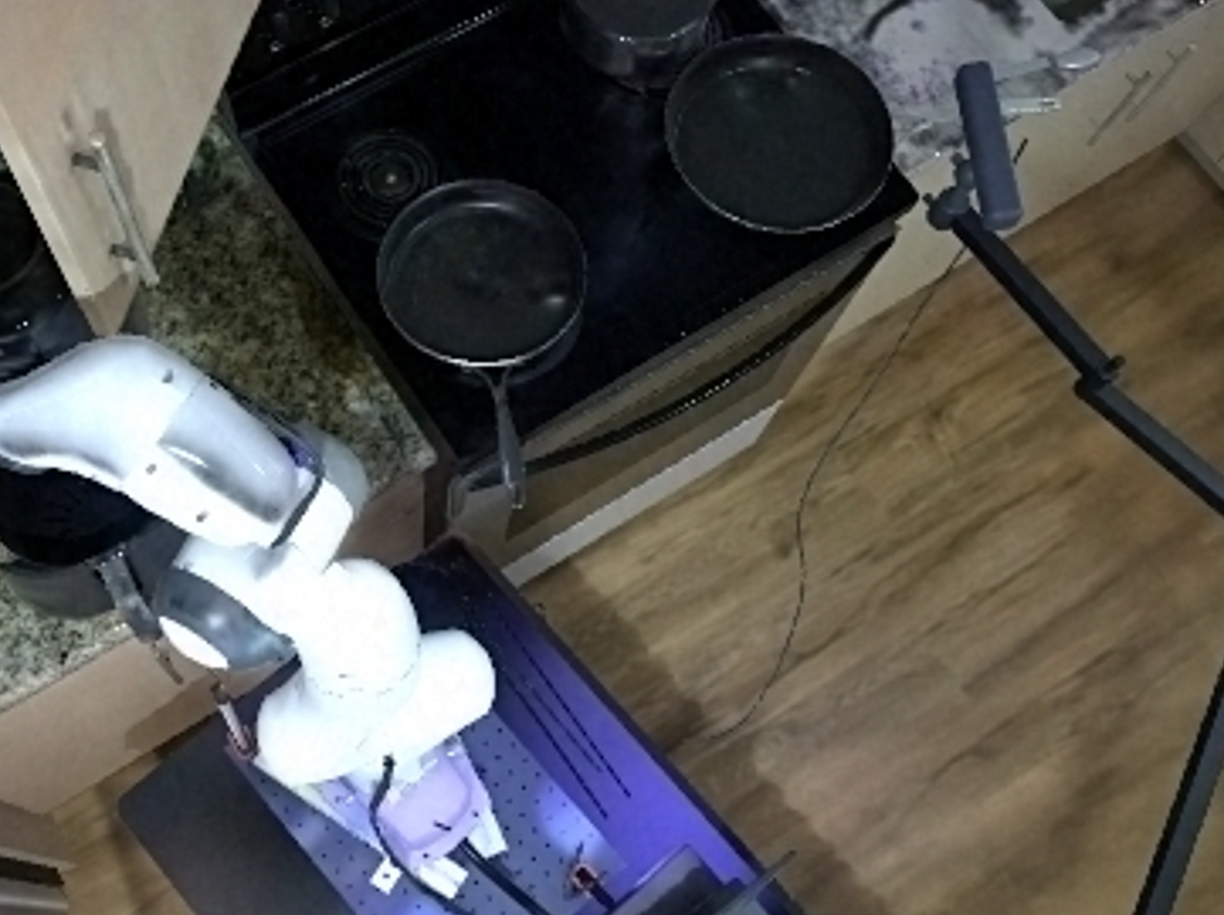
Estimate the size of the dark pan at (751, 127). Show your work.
Physical size ≈ 31.2 cm
Edge pixels: (675, 83), (881, 183)
Apparent size = √((881 − 675)² + (183 − 83)²) = 229 px
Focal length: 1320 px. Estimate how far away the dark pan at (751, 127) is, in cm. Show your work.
Distance = focal length × physical size ÷ apparent size = 1320 × 31.2 ÷ 229 = 179.8 cm
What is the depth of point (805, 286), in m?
1.87
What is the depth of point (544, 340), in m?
1.74
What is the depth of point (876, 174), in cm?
179.9
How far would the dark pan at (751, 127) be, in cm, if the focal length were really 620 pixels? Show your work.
Distance = focal length × physical size ÷ apparent size = 620 × 31.2 ÷ 229 = 84.5 cm
